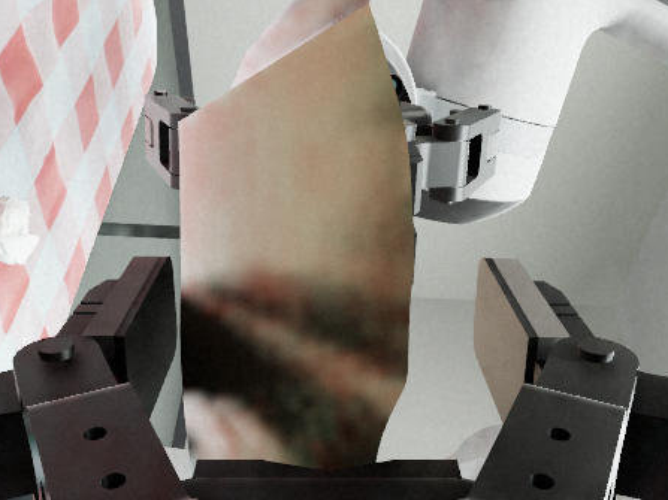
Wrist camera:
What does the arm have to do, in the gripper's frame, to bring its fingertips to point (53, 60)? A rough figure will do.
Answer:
16 centimeters to the left, then 1 centimeter up, then 33 centimeters forward
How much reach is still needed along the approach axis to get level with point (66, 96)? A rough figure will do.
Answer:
35 centimeters
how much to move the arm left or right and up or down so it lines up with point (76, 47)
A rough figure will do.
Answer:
16 centimeters to the left, then 1 centimeter up
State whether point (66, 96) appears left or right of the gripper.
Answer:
left
